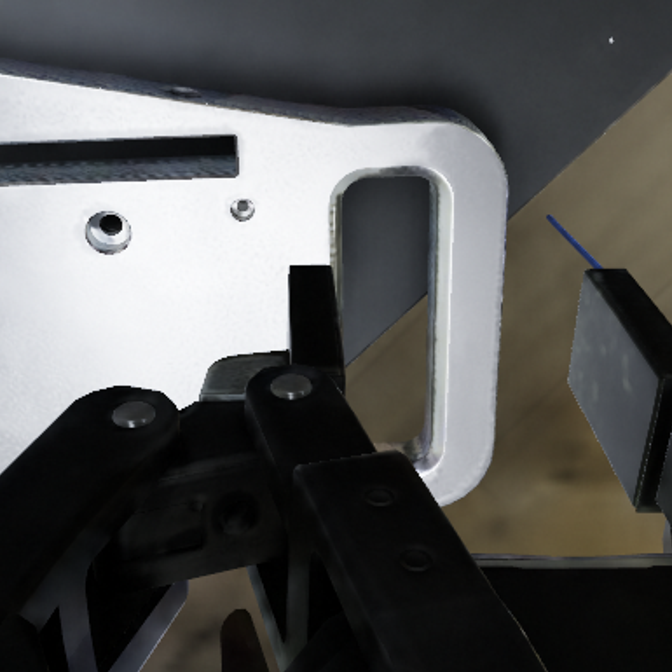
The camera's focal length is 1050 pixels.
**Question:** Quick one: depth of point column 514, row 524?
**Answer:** about 51.6 inches

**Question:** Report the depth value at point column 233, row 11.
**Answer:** about 11.3 inches

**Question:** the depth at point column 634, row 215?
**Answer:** about 45.0 inches

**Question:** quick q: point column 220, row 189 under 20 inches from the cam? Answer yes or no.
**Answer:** yes

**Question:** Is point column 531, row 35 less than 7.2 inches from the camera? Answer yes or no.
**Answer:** no

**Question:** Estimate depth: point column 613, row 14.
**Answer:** about 11.6 inches

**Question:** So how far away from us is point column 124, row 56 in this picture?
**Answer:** about 11.4 inches

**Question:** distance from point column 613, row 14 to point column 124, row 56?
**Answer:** about 5.4 inches

